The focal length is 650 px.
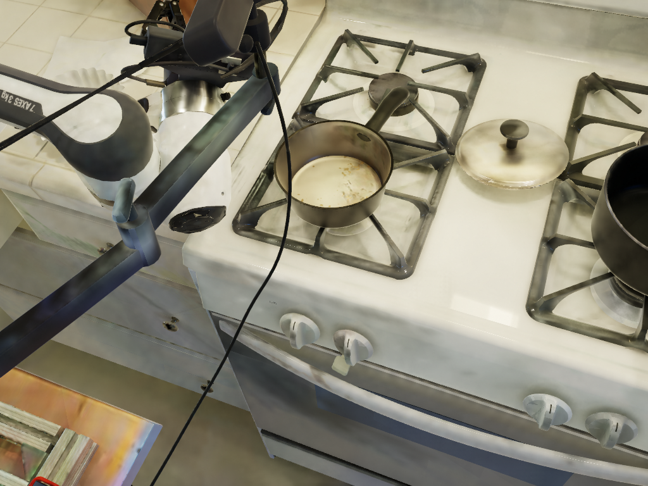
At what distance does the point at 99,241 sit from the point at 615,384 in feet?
2.598

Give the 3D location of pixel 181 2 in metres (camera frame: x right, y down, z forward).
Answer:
(-0.238, -0.403, 1.082)

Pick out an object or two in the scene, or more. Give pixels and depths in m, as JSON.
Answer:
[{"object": "burner grate", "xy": [544, 306], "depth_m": 0.782}, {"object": "stove grate", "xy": [470, 62], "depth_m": 1.048}, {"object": "saucepan", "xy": [336, 153], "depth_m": 0.925}, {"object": "stove knob", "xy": [542, 410], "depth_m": 0.782}]

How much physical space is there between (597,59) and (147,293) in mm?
866

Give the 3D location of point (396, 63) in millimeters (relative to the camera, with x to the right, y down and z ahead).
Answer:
(124, -307, 1105)

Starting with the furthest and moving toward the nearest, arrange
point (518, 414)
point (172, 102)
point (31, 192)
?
point (31, 192) > point (518, 414) > point (172, 102)

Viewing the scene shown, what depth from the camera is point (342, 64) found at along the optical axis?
1.106 m

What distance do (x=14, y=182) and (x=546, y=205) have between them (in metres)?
0.784

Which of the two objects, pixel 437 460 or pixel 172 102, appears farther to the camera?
pixel 437 460

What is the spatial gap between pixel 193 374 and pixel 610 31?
1.090 metres

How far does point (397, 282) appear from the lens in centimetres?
82.9

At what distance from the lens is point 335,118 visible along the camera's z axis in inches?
41.37

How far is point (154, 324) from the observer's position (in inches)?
51.61

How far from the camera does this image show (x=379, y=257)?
887 mm

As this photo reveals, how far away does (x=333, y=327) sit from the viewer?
0.863 metres

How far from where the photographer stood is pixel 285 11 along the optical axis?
73.9 centimetres

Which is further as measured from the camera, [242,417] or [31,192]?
[242,417]

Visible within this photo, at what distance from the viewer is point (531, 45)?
106.3 cm
